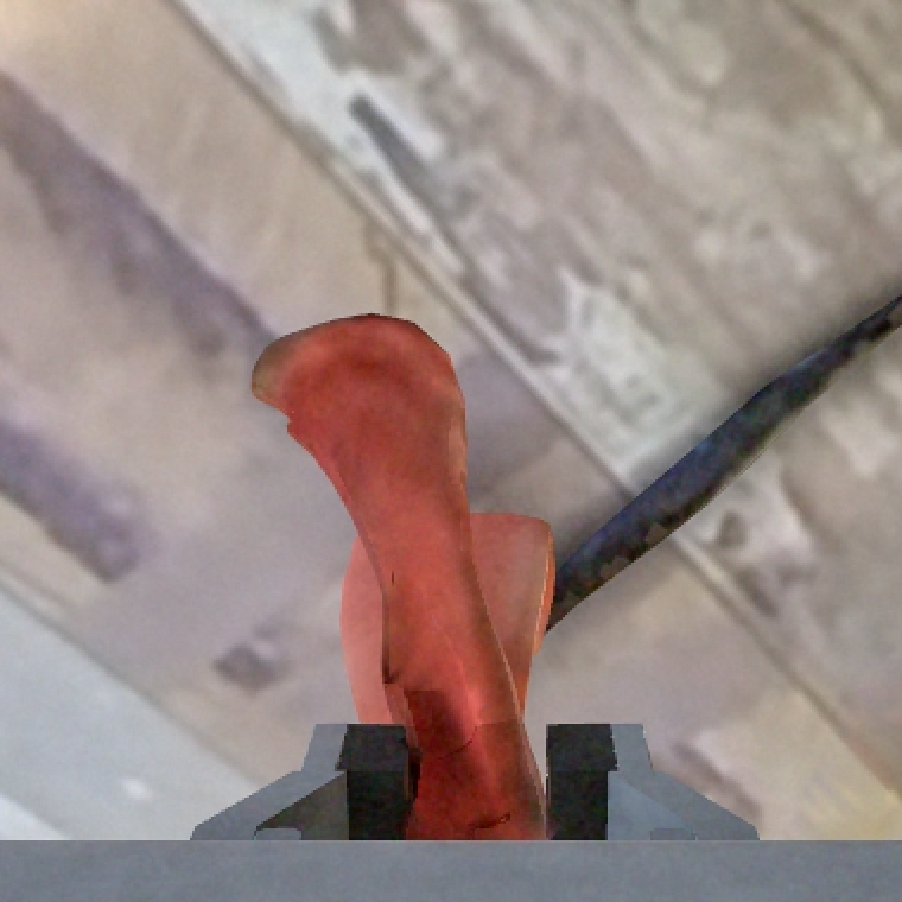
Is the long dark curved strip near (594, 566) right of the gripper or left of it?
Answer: Right
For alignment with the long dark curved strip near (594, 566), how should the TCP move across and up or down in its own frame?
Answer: Right by 3.1cm; down by 3.4cm
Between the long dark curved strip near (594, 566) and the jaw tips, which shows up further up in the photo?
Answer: The long dark curved strip near (594, 566)
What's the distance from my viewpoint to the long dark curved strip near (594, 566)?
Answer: 38.6cm
